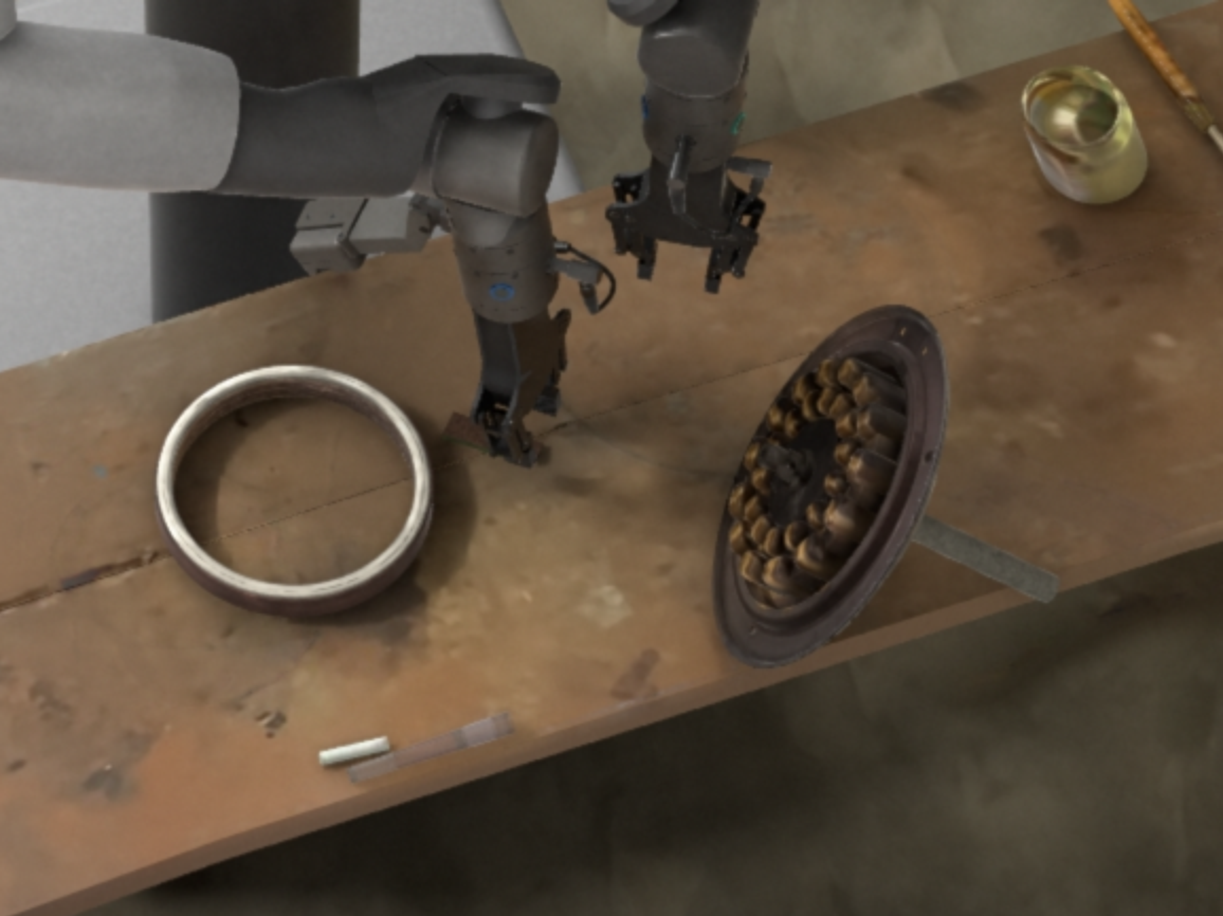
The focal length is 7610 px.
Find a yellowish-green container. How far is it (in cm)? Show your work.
Location: (1088, 108)
Edge pixels: (1055, 65), (1110, 202)
Span in the image = √((1110 - 1055)² + (202 - 65)²) = 148 px
Physical span ≈ 9.1 cm
Depth = focal length × physical span / span in the image = 7610 × 9.1 / 148 = 467.9 cm
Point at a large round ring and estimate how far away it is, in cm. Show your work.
Location: (375, 578)
Edge pixels: (154, 490), (433, 490)
Span in the image = 433 - 154 = 279 px
Physical span ≈ 16.4 cm
Depth = focal length × physical span / span in the image = 7610 × 16.4 / 279 = 447.3 cm
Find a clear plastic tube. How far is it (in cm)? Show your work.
Location: (504, 728)
Edge pixels: (349, 776), (514, 721)
Span in the image = √((514 - 349)² + (776 - 721)²) = 174 px
Physical span ≈ 10.1 cm
Depth = focal length × physical span / span in the image = 7610 × 10.1 / 174 = 441.7 cm
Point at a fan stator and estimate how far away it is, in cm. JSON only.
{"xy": [874, 445], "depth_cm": 433.5}
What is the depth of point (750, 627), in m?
4.418
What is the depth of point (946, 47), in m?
5.293
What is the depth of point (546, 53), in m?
5.281
